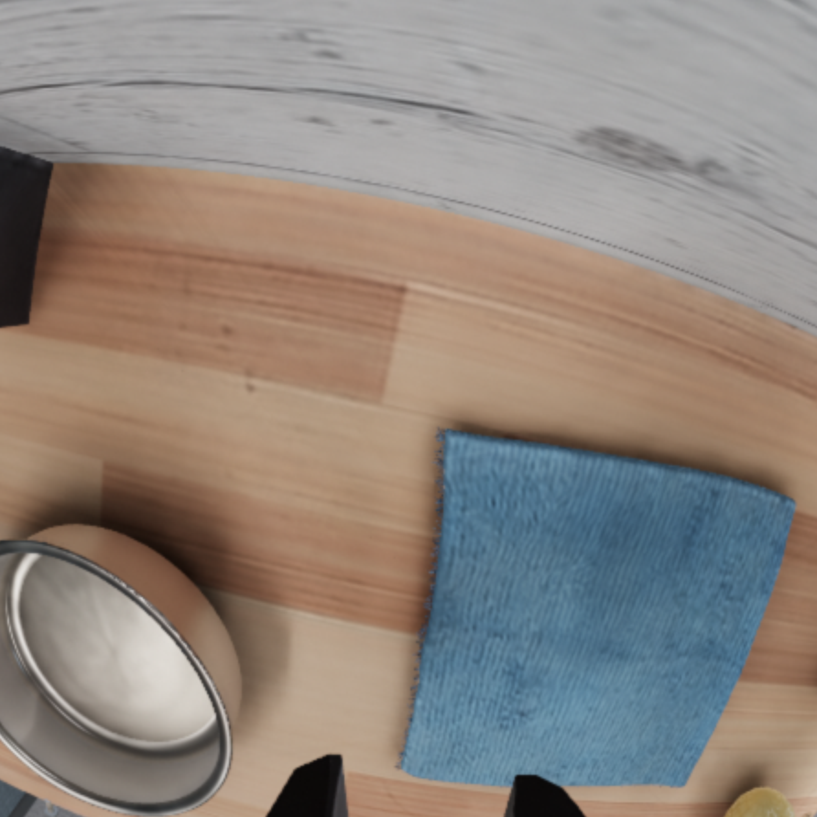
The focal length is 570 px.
Query: How far should the hand move laterally to line up with the metal pan at [39, 654]?
(A) right: 0.134m
(B) left: 0.134m
Result: (B) left: 0.134m
Query: How far past the fingertips, in the pointing direction, is the blue cloth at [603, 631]?
(A) 0.043m
(B) 0.066m
(C) 0.102m
(D) 0.027m
Result: (A) 0.043m
Query: How far does the surface at [403, 297] sit from the gripper fingertips?
(A) 0.115m
(B) 0.033m
(C) 0.018m
(D) 0.062m
Result: (A) 0.115m
Query: Give me the range from the camera to the metal pan at [39, 654].
(A) 0.077m
(B) 0.111m
(C) 0.161m
(D) 0.053m
Result: (C) 0.161m
Query: how much do we translate the arm in the plane normal to the approach direction to target the blue cloth
(A) left: 0.049m, then up: 0.017m
(B) right: 0.049m, then up: 0.017m
Result: (B) right: 0.049m, then up: 0.017m
Query: What is the two-direction offset between the gripper axis and the surface at [544, 612]?
(A) left: 0.032m, then down: 0.024m
(B) right: 0.032m, then up: 0.024m
(C) left: 0.032m, then up: 0.024m
(D) right: 0.032m, then down: 0.024m
Result: (B) right: 0.032m, then up: 0.024m
Query: Looking at the image, how far left or right of the fingertips is the surface at [810, 409]?
(A) left: 0.111m
(B) right: 0.111m
Result: (B) right: 0.111m
